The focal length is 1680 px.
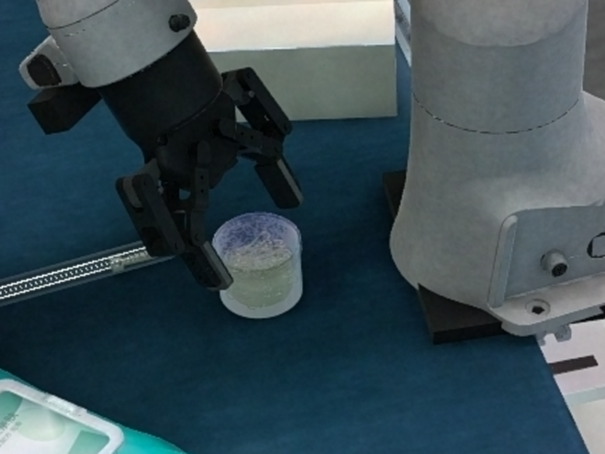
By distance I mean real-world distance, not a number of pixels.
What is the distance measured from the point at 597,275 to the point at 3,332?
0.408 m

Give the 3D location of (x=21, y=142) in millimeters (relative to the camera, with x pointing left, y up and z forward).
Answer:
(221, 67, 1317)

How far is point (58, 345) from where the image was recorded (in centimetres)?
114.3

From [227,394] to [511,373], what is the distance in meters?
0.186

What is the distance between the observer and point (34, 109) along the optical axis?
1120 millimetres

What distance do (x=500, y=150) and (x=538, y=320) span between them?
0.408 ft

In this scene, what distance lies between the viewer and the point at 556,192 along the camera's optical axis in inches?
42.73

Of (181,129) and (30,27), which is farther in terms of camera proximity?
(30,27)

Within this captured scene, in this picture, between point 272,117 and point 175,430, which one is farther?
point 272,117

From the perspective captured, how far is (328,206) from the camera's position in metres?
1.237

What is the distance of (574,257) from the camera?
3.678 feet

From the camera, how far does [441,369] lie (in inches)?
43.59

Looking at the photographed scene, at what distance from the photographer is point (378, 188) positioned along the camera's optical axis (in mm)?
1250

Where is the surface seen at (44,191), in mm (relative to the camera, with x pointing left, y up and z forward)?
(196, 27, 1269)

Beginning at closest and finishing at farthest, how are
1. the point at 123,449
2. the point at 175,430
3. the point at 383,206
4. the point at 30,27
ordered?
the point at 123,449 < the point at 175,430 < the point at 383,206 < the point at 30,27

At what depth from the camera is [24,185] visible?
1.275 m

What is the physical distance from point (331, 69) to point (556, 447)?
37.3 centimetres
